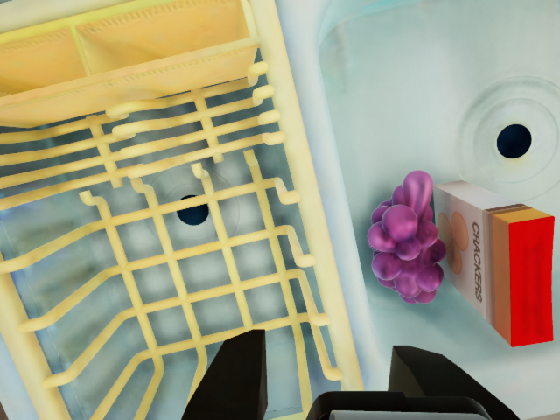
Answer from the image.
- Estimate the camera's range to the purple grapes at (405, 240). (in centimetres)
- 16.6 centimetres, roughly.
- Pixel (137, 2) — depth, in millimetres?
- Estimated at 119 millimetres.
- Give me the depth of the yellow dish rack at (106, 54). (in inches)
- 5.5 inches, roughly.
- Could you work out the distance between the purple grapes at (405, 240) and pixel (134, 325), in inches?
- Straight line: 6.0 inches.
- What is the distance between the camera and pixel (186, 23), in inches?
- Looks like 5.3 inches.
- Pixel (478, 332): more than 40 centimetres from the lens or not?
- no
